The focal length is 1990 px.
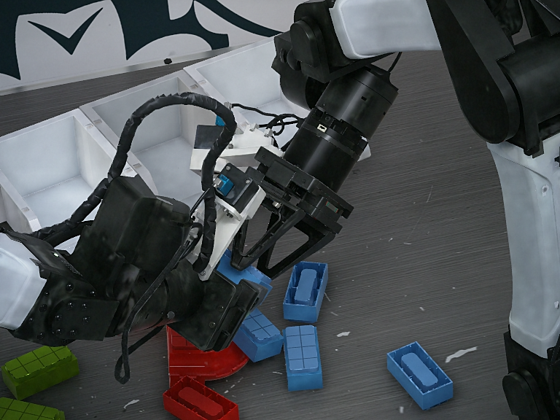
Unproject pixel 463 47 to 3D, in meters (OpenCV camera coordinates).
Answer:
(0.137, -0.121, 1.485)

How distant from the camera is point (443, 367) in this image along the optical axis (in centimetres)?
184.1

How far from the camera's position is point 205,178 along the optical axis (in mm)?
1600

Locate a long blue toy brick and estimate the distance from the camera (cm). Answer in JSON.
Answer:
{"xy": [307, 363], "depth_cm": 181.9}

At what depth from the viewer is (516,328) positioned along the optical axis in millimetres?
1612

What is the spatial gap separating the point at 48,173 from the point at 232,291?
49.4cm

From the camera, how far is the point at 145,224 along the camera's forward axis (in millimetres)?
1536

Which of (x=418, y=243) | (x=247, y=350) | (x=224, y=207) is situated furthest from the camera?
(x=418, y=243)

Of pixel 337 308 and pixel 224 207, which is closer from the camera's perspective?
pixel 224 207

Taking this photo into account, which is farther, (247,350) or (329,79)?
(247,350)

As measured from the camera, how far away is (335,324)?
1.90 m

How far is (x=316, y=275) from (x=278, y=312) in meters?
0.05

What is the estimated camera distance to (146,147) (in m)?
2.12

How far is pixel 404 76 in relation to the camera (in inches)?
86.86

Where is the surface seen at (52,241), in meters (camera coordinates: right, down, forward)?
(-0.179, 0.025, 1.567)

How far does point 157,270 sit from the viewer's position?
5.095 ft

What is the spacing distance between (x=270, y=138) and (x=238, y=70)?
1.232 feet

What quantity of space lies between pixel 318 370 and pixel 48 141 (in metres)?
0.42
